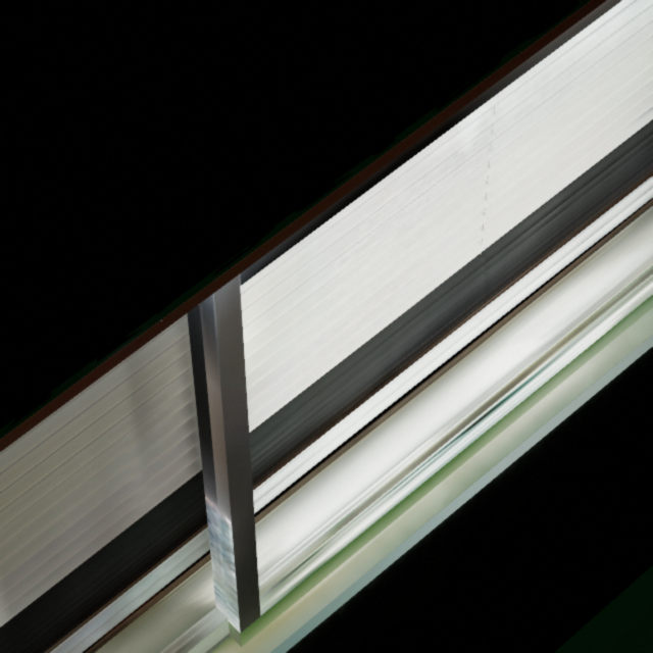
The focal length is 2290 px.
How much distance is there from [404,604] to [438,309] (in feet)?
2.021

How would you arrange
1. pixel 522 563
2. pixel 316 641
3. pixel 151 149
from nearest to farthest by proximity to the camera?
pixel 151 149 < pixel 316 641 < pixel 522 563

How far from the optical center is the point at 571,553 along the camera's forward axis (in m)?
4.000

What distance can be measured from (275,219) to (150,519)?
24.36 inches

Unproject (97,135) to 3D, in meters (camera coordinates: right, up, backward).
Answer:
(-0.208, 0.173, -2.073)

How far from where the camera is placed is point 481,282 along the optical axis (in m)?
3.145

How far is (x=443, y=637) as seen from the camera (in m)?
3.783

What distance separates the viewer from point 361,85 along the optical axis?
2.365 metres

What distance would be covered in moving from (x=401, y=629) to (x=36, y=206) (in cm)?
167.6

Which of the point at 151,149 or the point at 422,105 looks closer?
the point at 151,149

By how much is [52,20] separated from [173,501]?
1.108 m

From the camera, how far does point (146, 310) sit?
2349 millimetres

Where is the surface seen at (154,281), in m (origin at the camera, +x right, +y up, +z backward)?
(-0.174, 0.046, -2.321)

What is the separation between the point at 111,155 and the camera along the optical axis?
83.14 inches

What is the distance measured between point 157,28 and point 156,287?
37.7 centimetres

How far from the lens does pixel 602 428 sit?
3.667 meters

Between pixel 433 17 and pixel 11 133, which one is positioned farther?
pixel 433 17

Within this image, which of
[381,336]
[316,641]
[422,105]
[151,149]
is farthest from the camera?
[316,641]

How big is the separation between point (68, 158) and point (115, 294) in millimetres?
250

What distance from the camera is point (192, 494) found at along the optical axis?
2940mm

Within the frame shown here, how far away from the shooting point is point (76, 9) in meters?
1.926

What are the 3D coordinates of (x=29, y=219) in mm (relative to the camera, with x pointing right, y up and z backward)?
(-271, 97, -2083)

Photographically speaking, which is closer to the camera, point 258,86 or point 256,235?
point 258,86
